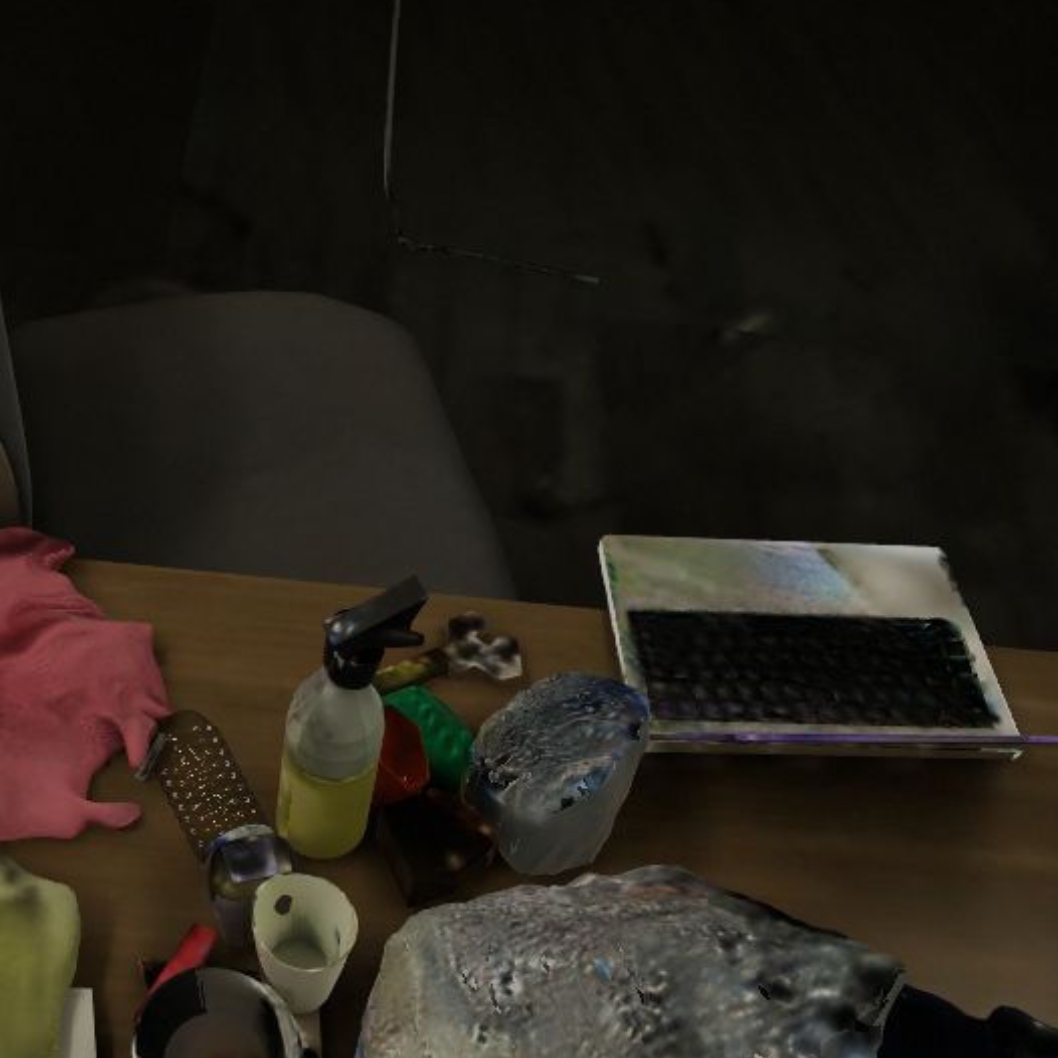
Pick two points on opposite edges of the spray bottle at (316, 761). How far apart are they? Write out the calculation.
Real span ≈ 6.3 cm
Edges: (282, 756), (375, 771)
Apparent span = √((375 − 282)² + (771 − 756)²) = 94 px
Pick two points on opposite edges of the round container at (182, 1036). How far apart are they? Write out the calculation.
Real span ≈ 10.4 cm
Edges: (132, 1046), (301, 1046)
Apparent span = 301 − 132 = 169 px
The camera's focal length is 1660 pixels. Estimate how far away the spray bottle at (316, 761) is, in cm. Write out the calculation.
Distance from the camera = focal length × real span ÷ apparent span = 1660 × 6.3 ÷ 94 = 111.3 cm
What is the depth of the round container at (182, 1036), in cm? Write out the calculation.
Distance from the camera = focal length × real span ÷ apparent span = 1660 × 10.4 ÷ 169 = 102.2 cm
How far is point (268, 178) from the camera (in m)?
2.931
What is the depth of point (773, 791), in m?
1.267
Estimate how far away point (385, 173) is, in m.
2.956
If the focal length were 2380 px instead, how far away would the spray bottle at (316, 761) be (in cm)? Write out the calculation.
Distance from the camera = focal length × real span ÷ apparent span = 2380 × 6.3 ÷ 94 = 159.5 cm
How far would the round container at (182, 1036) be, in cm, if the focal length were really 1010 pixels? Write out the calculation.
Distance from the camera = focal length × real span ÷ apparent span = 1010 × 10.4 ÷ 169 = 62.2 cm
